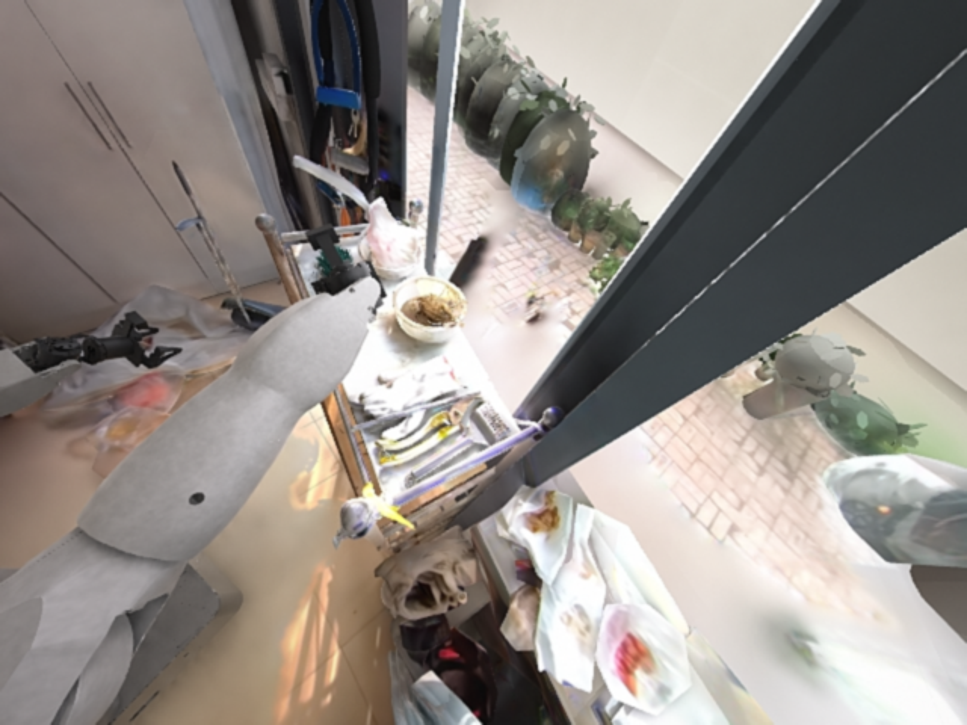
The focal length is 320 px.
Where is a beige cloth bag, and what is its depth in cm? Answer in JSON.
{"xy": [410, 580], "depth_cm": 74.8}
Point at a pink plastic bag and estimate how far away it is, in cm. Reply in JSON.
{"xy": [142, 396], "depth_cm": 141.2}
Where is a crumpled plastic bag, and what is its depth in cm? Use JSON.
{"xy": [399, 248], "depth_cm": 66.0}
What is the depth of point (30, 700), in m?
0.209
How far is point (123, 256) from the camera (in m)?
1.490
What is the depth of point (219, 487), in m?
0.286
